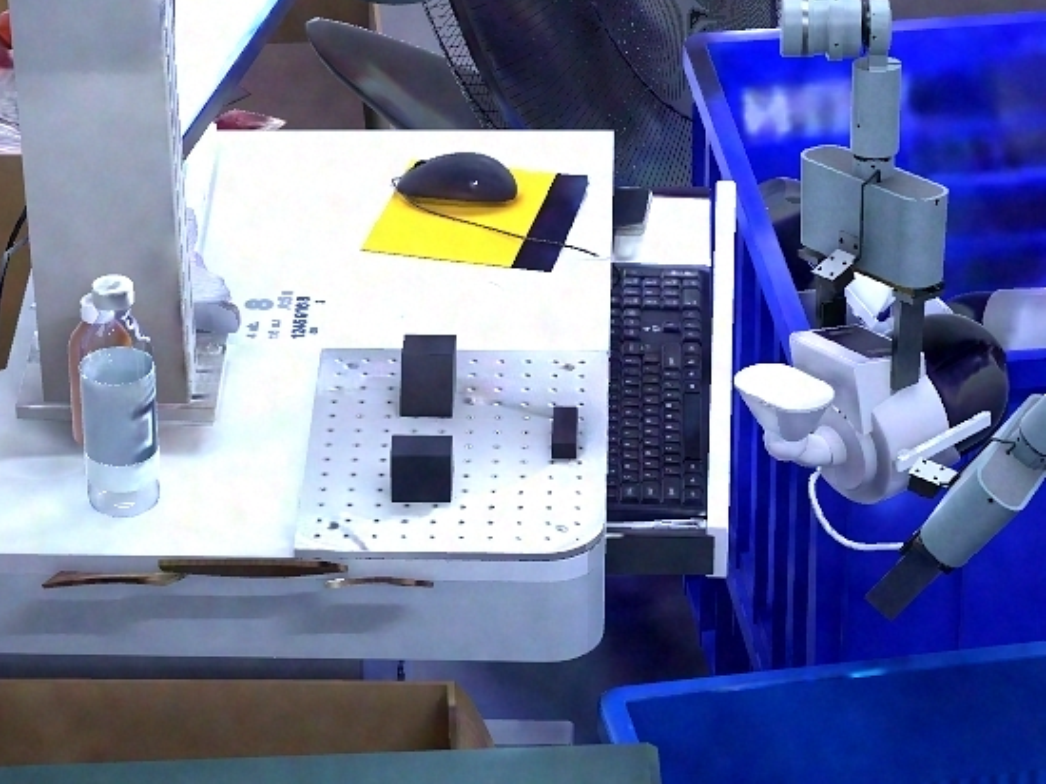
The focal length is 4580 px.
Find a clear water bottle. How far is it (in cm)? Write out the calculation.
Position in the image: (128, 463)
Edge pixels: (82, 414), (155, 410)
Span in the image = √((155 - 82)² + (414 - 410)²) = 73 px
Physical span ≈ 6.3 cm
Depth = focal length · physical span / span in the image = 4580 · 6.3 / 73 = 395.3 cm
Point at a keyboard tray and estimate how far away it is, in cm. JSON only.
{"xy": [660, 541], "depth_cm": 400.8}
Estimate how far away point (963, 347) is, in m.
4.075
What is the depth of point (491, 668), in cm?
514.2
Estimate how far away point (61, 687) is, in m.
3.940
